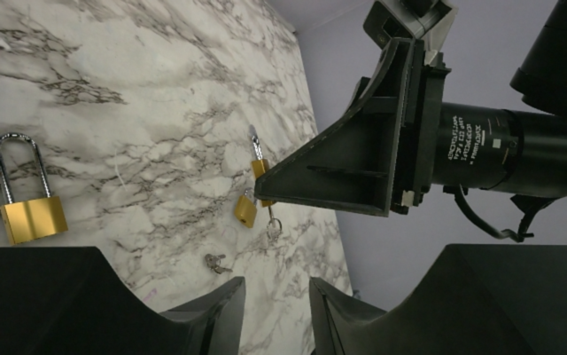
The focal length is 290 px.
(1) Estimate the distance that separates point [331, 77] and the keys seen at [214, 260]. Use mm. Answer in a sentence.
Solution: Going straight from point [331, 77] to the keys seen at [214, 260] covers 643 millimeters.
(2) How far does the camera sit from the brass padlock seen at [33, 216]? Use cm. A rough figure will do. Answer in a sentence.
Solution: The camera is separated from the brass padlock seen at [33, 216] by 19 centimeters.
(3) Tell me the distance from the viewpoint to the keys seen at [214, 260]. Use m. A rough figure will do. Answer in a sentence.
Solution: Relative to the camera, the keys seen at [214, 260] sits at a depth of 0.33 meters.
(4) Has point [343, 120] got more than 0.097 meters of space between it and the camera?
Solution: yep
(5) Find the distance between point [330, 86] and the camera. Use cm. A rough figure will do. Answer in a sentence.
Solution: From the viewpoint of this photo, point [330, 86] is 81 centimeters away.
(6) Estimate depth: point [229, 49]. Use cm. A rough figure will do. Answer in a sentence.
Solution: Looking through the camera, point [229, 49] is about 47 centimeters away.
